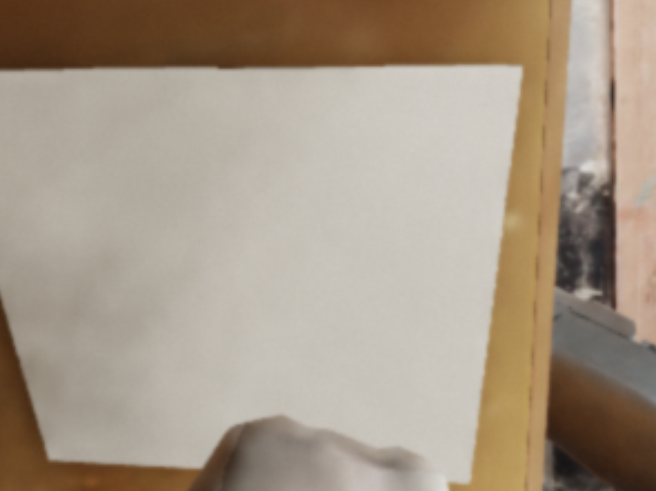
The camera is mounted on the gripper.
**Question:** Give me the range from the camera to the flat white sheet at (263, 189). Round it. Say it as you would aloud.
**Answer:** Fifteen centimetres.

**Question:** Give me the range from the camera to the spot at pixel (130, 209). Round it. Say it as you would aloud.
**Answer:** Fourteen centimetres.

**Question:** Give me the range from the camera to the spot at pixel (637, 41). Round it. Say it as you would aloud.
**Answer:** Ninety-six centimetres.

